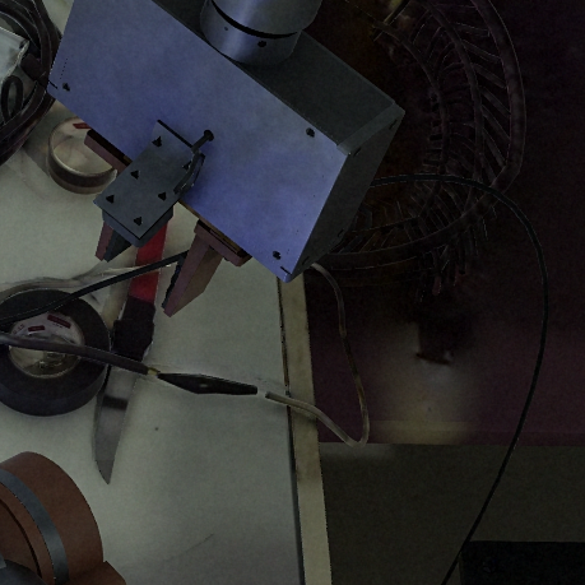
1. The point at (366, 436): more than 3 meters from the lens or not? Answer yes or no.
no
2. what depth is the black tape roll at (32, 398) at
around 1.16 meters
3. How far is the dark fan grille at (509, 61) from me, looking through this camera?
around 1.63 meters
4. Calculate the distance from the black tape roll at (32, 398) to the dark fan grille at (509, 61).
around 0.60 meters
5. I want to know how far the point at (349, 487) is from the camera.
around 2.04 meters
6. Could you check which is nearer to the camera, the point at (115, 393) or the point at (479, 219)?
the point at (115, 393)
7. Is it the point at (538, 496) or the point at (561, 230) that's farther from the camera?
the point at (538, 496)
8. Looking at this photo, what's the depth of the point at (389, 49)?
around 1.69 meters
